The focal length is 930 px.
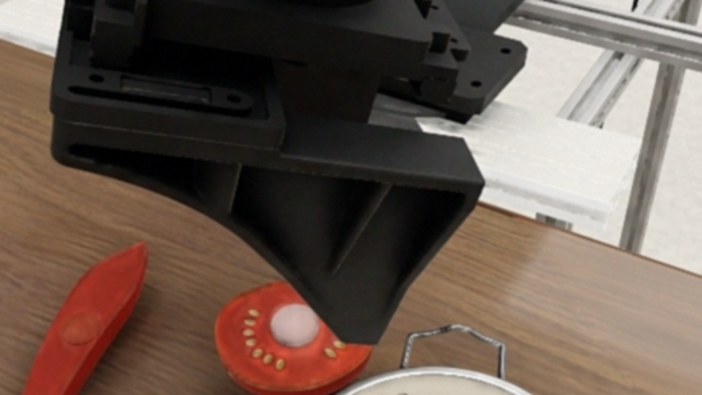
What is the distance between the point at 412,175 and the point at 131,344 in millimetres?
203

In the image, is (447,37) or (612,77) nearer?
(447,37)

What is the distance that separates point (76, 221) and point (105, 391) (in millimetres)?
110

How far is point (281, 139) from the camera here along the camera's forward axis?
0.207 m

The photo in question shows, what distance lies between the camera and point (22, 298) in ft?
1.317

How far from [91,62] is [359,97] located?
4.69 inches

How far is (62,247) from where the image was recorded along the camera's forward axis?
0.427 metres

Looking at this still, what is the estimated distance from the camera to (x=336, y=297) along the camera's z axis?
264 mm

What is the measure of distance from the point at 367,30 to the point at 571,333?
0.206m

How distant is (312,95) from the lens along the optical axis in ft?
1.010

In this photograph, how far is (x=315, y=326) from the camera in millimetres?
343

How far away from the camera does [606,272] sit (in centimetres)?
40.7

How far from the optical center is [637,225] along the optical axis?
91.4cm

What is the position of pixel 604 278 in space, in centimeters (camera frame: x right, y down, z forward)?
(11.1, 3.5, 40.4)

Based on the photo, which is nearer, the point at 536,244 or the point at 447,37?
the point at 447,37

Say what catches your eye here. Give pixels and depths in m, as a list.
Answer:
- long thin red vegetable (80, 328): 0.365 m

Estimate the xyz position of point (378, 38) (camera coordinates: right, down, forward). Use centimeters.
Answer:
(0.7, -3.7, 21.9)

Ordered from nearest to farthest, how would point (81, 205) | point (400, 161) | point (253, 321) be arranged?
1. point (400, 161)
2. point (253, 321)
3. point (81, 205)
